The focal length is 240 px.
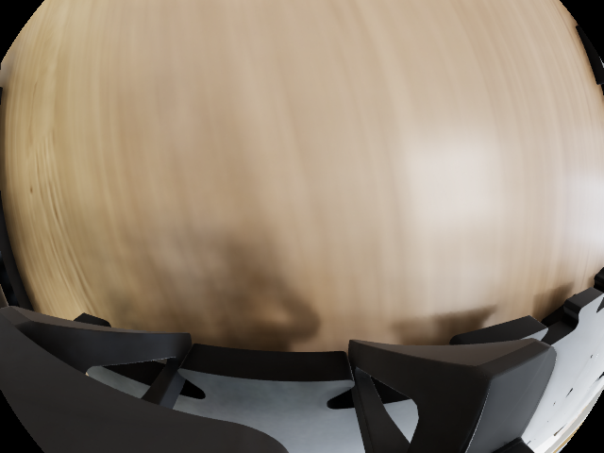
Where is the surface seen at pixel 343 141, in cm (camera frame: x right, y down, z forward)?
(1.7, -3.5, 9.1)

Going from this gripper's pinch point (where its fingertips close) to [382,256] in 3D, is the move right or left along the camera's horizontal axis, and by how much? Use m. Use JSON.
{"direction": "right", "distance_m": 0.051}

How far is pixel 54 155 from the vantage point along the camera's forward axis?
9.2cm

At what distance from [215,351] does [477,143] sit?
0.15 m

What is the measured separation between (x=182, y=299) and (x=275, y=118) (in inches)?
3.90

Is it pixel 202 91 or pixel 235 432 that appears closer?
pixel 235 432

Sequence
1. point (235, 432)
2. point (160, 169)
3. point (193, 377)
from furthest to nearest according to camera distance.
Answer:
point (160, 169)
point (193, 377)
point (235, 432)

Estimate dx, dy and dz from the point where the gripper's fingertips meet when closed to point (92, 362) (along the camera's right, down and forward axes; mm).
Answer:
(-37, -20, -55)

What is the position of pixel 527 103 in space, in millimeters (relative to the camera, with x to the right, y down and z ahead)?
(135, -74, 81)

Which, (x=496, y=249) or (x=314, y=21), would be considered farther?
(x=496, y=249)

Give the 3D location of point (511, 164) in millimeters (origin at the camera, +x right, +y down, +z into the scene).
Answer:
(115, -34, 90)

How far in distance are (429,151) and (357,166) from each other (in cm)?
3.5

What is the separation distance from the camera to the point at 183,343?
82 mm

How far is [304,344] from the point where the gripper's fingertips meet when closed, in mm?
28

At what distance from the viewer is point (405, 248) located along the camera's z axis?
100mm

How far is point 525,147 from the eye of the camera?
3.43 inches

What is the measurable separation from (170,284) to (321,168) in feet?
0.31

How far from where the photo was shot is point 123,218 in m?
0.10

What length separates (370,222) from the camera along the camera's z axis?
9.8 centimetres

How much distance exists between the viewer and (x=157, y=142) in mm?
92

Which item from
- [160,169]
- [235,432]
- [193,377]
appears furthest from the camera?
[160,169]

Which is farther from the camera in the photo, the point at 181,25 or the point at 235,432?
the point at 181,25

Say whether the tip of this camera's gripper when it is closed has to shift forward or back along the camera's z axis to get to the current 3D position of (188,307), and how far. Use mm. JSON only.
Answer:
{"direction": "forward", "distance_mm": 19}

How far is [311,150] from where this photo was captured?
0.09m

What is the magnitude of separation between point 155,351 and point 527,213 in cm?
19.3

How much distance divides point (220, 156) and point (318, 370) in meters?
0.09

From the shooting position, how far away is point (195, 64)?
0.08 m
